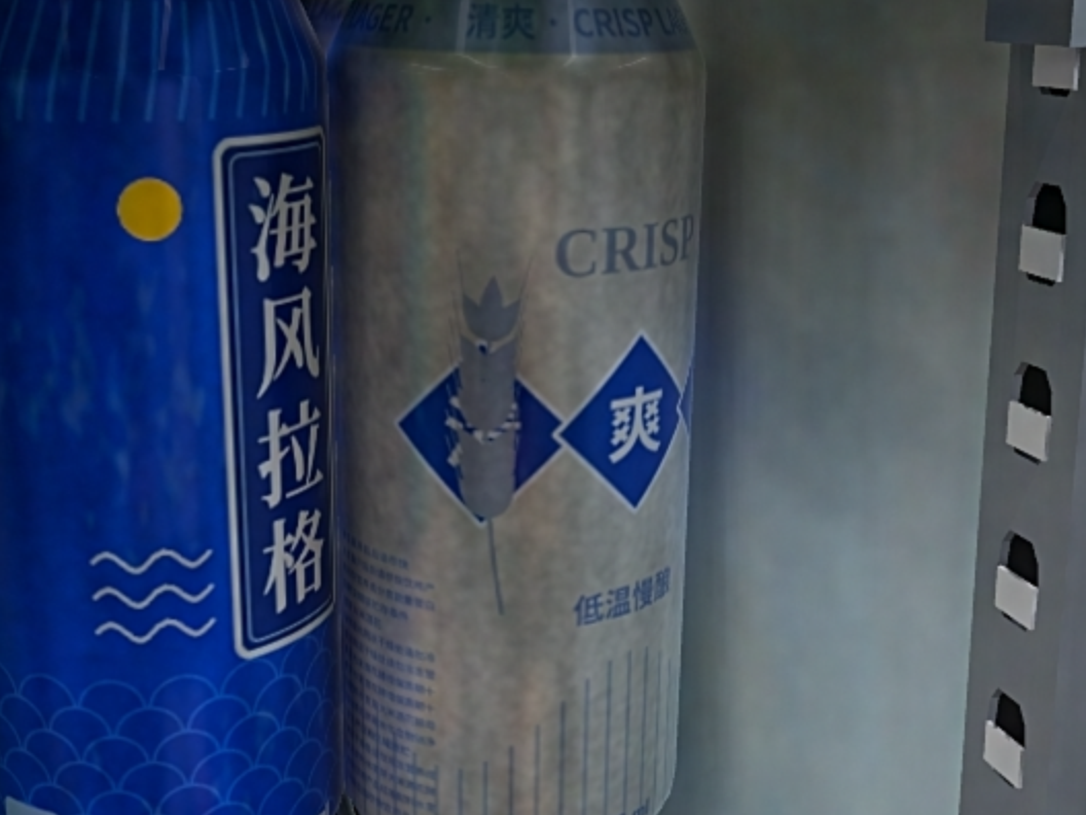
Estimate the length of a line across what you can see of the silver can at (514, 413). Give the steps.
Physical size ≈ 6.2 cm
Endpoints: (335, 413), (690, 413)
Size in pixels = 690 − 335 = 355 px
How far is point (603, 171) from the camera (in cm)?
23.7
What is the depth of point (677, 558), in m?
0.274
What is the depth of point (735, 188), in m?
0.263
